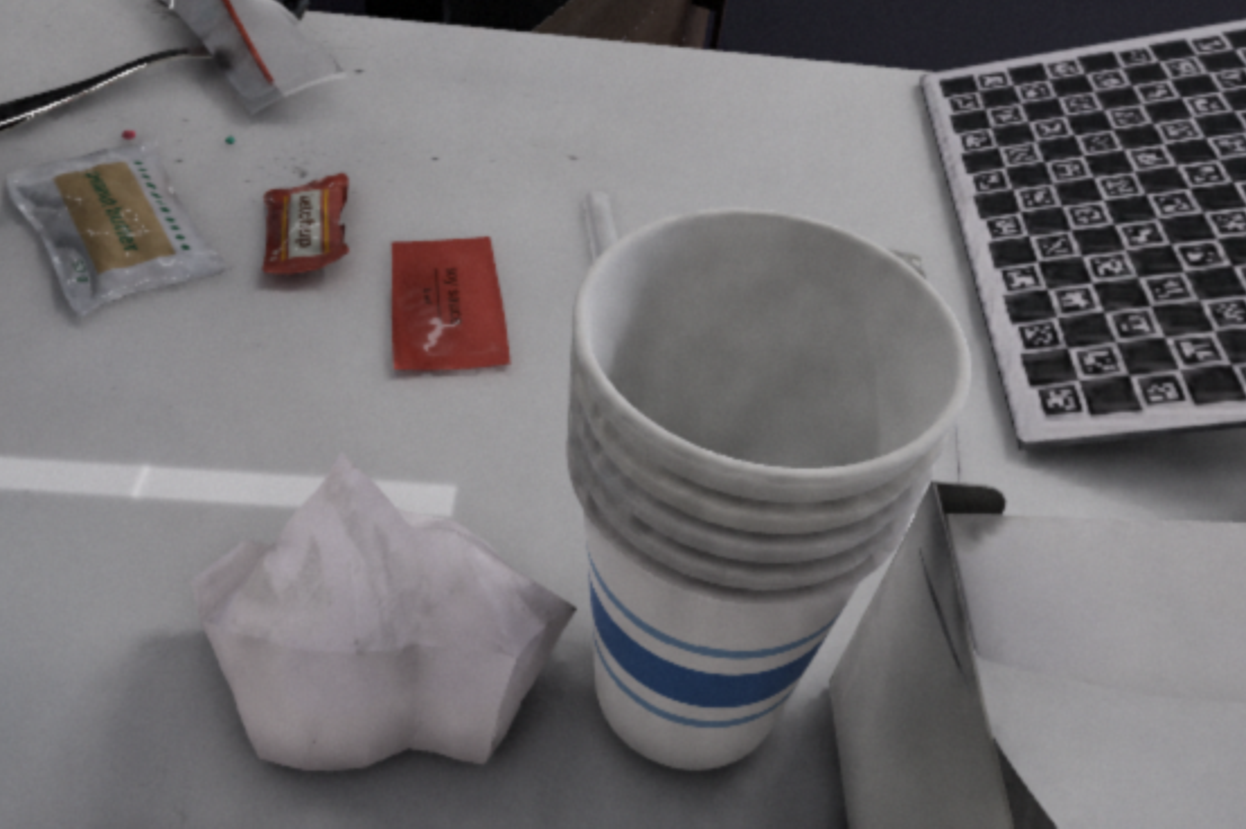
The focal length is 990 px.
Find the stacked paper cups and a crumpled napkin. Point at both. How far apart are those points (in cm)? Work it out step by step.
Stacked paper cups: pixel (697, 568), depth ≈ 22.0 cm
Crumpled napkin: pixel (323, 674), depth ≈ 27.7 cm
Gap across the image ≈ 10.9 cm
Depth gap = 27.7 - 22.0 = 5.7 cm
Straight-line distance = √(gap across the image² + depth gap²) = √(10.9² + 5.7²) = 12.3 cm
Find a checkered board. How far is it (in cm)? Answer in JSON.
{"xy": [1157, 192], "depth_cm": 49.5}
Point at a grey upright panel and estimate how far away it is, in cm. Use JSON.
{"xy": [884, 679], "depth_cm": 27.9}
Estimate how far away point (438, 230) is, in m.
0.475
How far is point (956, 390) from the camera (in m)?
0.211
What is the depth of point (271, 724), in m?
0.286
